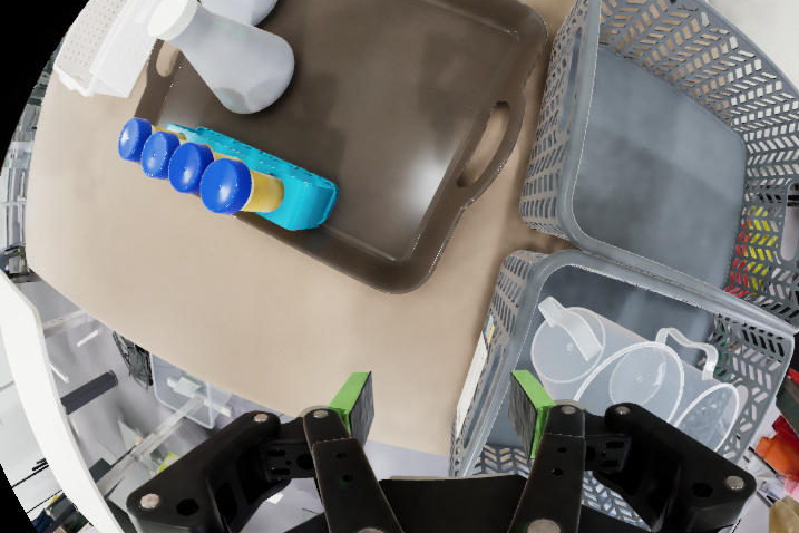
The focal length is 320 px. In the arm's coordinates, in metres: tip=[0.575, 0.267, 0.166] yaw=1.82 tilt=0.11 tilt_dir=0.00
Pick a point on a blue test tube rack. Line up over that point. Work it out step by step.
Blue test tube rack: at (300, 191)
Spot straight below the gripper: (441, 307)
Offset right in the image ~ -0.100 m
Offset up in the image ~ 0.100 m
Image right, in the arm's axes = (cos(yaw), sin(yaw)) = (cos(1.82), sin(1.82)) = (-0.247, 0.969)
Image up, in the arm's axes = (-sin(yaw), cos(yaw)) = (-0.969, -0.247)
Move = offset right * image right + offset up * image up = -0.100 * (-0.247, 0.969) + 0.100 * (-0.969, -0.247) = (-0.072, -0.122) m
New position = tip + move = (0.575, 0.267) + (-0.072, -0.122) = (0.503, 0.145) m
Distance to move = sqrt((-0.072)**2 + (-0.122)**2) = 0.142 m
Lined up before moving (within 0.02 m)? 0.142 >= 0.02, so no
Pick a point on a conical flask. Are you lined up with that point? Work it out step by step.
Conical flask: at (216, 54)
Spot straight below the gripper: (441, 307)
Offset right in the image ~ -0.163 m
Offset up in the image ~ 0.209 m
Image right, in the arm's axes = (cos(yaw), sin(yaw)) = (cos(1.82), sin(1.82)) = (-0.247, 0.969)
Image up, in the arm's axes = (-sin(yaw), cos(yaw)) = (-0.969, -0.247)
Move = offset right * image right + offset up * image up = -0.163 * (-0.247, 0.969) + 0.209 * (-0.969, -0.247) = (-0.162, -0.210) m
New position = tip + move = (0.575, 0.267) + (-0.162, -0.210) = (0.413, 0.057) m
Distance to move = sqrt((-0.162)**2 + (-0.210)**2) = 0.265 m
Lined up (within 0.02 m)? 0.265 >= 0.02, so no
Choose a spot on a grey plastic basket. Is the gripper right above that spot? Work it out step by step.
Grey plastic basket: at (685, 187)
Spot straight below the gripper: (441, 307)
Offset right in the image ~ 0.261 m
Offset up in the image ~ 0.124 m
Image right, in the arm's axes = (cos(yaw), sin(yaw)) = (cos(1.82), sin(1.82)) = (-0.247, 0.969)
Image up, in the arm's axes = (-sin(yaw), cos(yaw)) = (-0.969, -0.247)
Move = offset right * image right + offset up * image up = 0.261 * (-0.247, 0.969) + 0.124 * (-0.969, -0.247) = (-0.185, 0.222) m
New position = tip + move = (0.575, 0.267) + (-0.185, 0.222) = (0.390, 0.489) m
Distance to move = sqrt((-0.185)**2 + 0.222**2) = 0.289 m
Lined up (within 0.02 m)? 0.289 >= 0.02, so no
